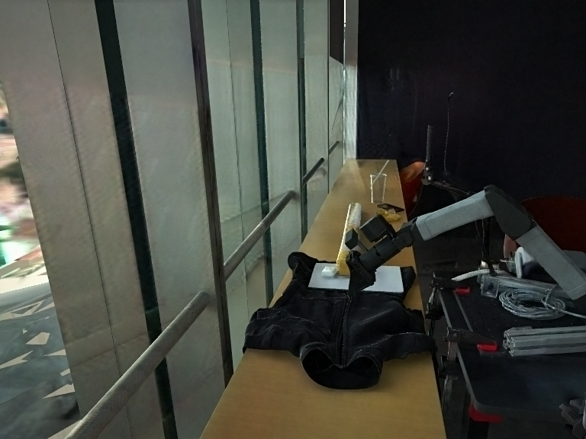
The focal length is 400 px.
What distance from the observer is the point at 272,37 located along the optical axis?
1.696 metres

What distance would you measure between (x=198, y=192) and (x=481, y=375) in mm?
704

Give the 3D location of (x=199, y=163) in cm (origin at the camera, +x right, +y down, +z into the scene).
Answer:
(-19.7, -11.8, 84.2)

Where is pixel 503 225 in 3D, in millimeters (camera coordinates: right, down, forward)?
(499, 14, 946)

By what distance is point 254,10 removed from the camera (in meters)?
1.677

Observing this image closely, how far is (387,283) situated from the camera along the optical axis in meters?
1.294

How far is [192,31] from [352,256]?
0.690 meters

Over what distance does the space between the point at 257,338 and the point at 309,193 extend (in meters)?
1.975

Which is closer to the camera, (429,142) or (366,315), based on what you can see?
(366,315)

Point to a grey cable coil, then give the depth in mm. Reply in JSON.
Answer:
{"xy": [540, 314], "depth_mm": 990}

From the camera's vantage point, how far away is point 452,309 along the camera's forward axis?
107.2 centimetres

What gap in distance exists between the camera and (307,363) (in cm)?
93.6

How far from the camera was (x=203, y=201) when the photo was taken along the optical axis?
868 millimetres

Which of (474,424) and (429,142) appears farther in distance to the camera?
(429,142)

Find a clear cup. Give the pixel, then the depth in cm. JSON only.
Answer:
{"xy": [375, 182], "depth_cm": 224.2}

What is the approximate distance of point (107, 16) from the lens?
0.787 m

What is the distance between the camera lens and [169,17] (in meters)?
0.763

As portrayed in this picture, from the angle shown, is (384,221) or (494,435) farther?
(494,435)

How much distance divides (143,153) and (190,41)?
0.255m

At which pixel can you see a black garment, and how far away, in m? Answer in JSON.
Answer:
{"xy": [383, 337], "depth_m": 1.012}
